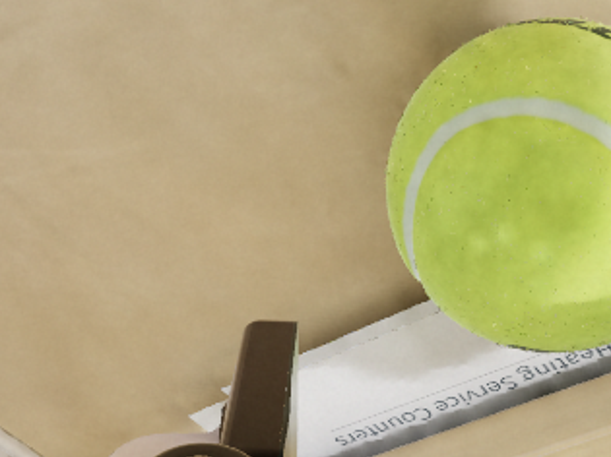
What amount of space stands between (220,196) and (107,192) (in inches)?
1.07

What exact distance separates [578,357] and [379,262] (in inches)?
2.45

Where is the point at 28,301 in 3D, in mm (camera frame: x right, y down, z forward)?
(-74, 20, 316)

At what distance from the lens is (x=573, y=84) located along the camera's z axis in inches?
8.05

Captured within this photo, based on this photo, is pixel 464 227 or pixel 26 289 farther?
pixel 26 289

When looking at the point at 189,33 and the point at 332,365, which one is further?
the point at 332,365

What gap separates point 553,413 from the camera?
301mm

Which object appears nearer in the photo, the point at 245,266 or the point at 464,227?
the point at 464,227

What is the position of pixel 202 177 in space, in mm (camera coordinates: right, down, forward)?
(-25, -12, 281)

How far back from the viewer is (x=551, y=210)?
20.1 cm

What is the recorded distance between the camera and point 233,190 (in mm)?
284

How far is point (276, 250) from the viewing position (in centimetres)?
29.8

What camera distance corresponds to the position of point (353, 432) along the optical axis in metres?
0.34

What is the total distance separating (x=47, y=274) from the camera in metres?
0.31

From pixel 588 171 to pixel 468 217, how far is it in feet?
0.07

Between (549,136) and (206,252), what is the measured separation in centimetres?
12.2

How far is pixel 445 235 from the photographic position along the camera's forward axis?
212 mm

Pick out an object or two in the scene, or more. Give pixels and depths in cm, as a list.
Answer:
- green ball (549, 212): 20.1 cm
